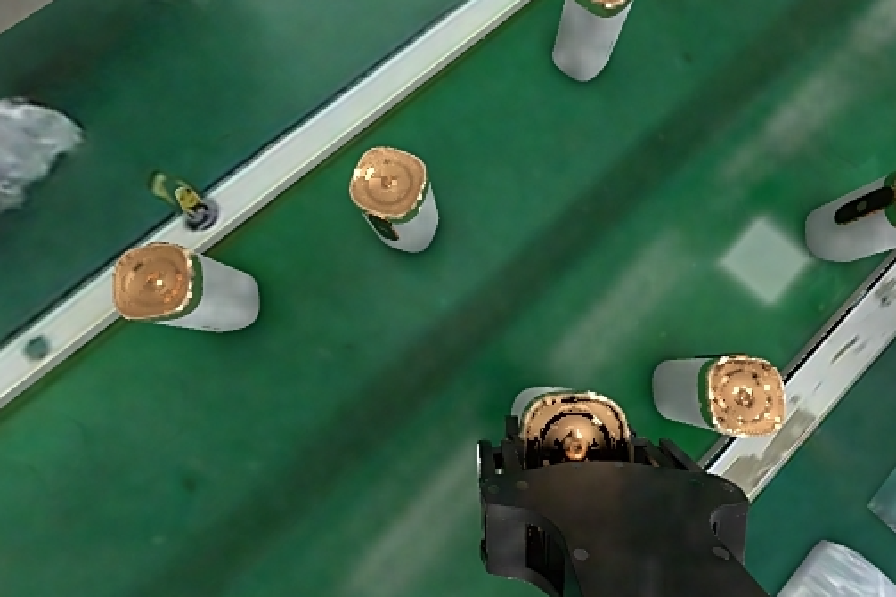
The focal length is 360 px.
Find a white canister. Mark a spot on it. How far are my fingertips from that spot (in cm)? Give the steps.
Where the fingertips would meet: at (564, 436), depth ≈ 18.7 cm
White canister: at (227, 302), depth ≈ 26.1 cm
Ahead = object depth - fingertip depth = 26.1 - 18.7 = 7.4 cm
Right of the fingertips ≈ -23.0 cm
Down from the fingertips ≈ -7.1 cm
Distance = √(ahead² + right² + down²) = √(7.4² + (-23.0)² + (-7.1)²) = 25.2 cm
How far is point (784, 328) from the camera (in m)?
0.308
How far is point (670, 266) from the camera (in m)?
0.315
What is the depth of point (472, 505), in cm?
27.9
